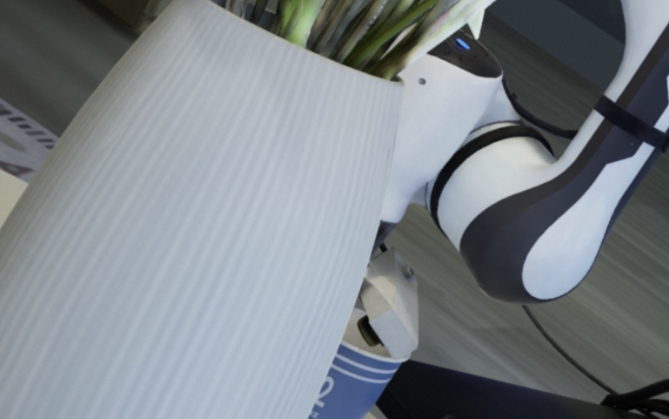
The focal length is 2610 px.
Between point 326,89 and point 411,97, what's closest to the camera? It looks like point 326,89 is nearer.
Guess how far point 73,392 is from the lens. Point 73,392 sits about 1.25 m away.
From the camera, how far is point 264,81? Somewhere near 1.23 m.
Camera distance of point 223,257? 1.24 m, roughly.
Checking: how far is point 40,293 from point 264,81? Approximately 0.15 m.
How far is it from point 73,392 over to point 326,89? Straight line: 0.19 m.
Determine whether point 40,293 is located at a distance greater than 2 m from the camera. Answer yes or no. no
